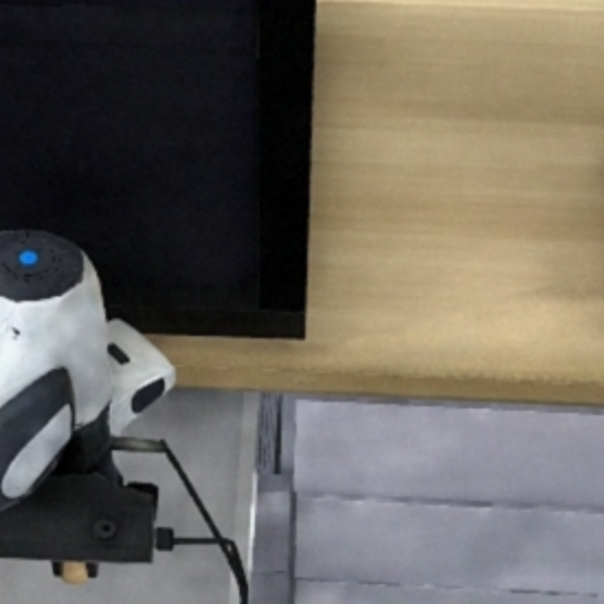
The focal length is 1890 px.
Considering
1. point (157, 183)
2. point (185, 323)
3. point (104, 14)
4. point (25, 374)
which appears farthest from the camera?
point (185, 323)

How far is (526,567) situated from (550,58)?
0.454m

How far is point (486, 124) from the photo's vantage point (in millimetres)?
1637

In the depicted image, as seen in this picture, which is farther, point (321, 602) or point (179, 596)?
point (321, 602)

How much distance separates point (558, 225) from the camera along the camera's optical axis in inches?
61.81

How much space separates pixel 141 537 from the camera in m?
1.233

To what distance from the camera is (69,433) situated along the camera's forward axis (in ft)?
3.878

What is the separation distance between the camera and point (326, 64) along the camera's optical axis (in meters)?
1.677

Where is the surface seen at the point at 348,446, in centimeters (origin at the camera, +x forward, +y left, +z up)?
(155.8, -3.8, -12.0)

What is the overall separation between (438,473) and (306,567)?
0.637 ft

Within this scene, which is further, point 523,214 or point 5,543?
point 523,214

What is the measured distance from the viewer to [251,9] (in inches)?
48.40

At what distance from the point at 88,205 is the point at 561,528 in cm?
52.3

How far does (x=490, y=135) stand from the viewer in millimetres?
1630

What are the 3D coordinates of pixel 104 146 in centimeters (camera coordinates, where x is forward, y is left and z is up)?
(134.0, 14.1, 11.1)

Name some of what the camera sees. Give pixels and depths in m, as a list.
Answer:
- counter drawer (569,541): 1.650 m

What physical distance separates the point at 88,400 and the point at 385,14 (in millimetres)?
627

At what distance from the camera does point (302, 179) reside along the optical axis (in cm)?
133.1
